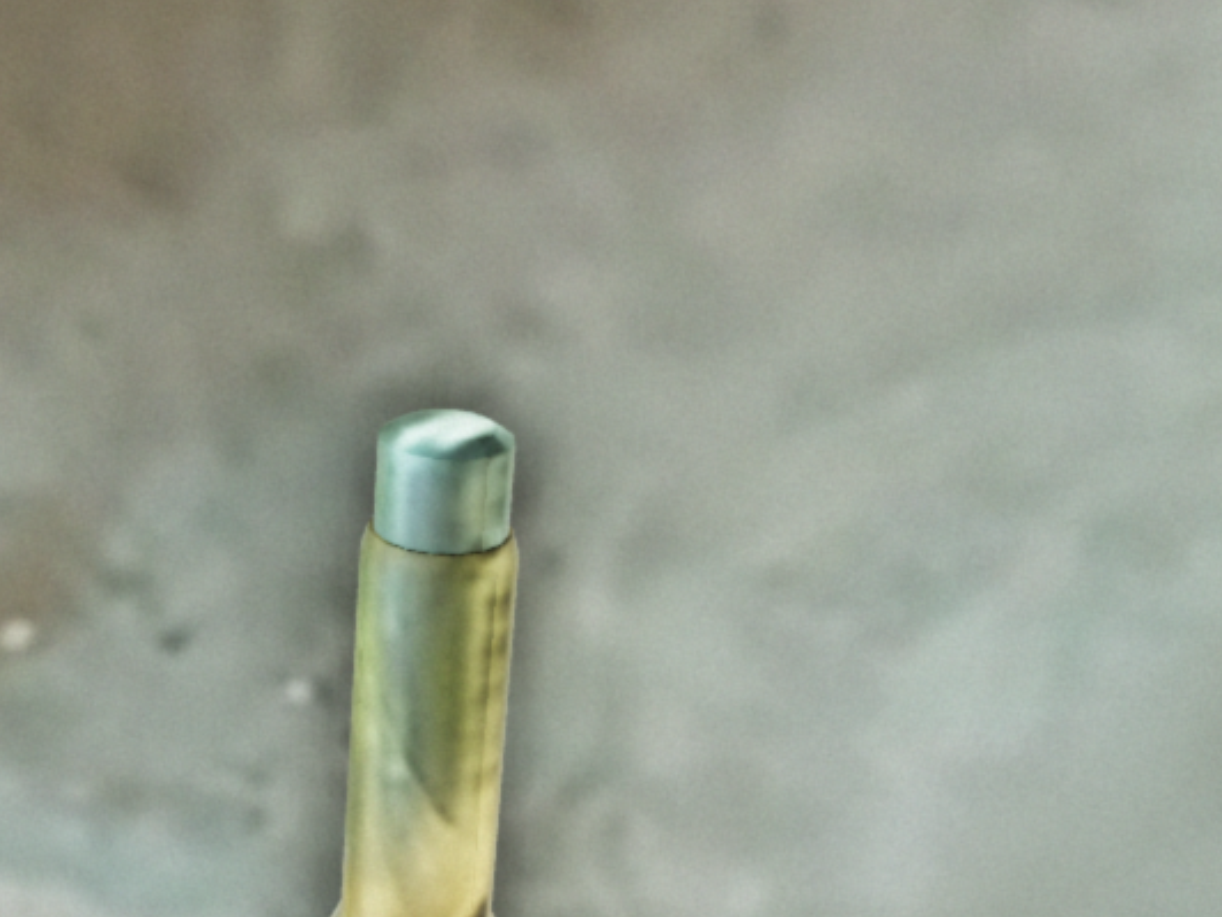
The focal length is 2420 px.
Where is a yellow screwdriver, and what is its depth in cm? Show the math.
Location: (414, 722)
Opposite edges: (347, 796), (498, 805)
Span in the image = √((498 − 347)² + (805 − 796)²) = 151 px
Actual span ≈ 1.3 cm
Depth = focal length × actual span ÷ span in the image = 2420 × 1.3 ÷ 151 = 20.8 cm
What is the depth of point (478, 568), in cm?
19.4
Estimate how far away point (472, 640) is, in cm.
19.6
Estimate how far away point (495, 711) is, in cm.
20.1
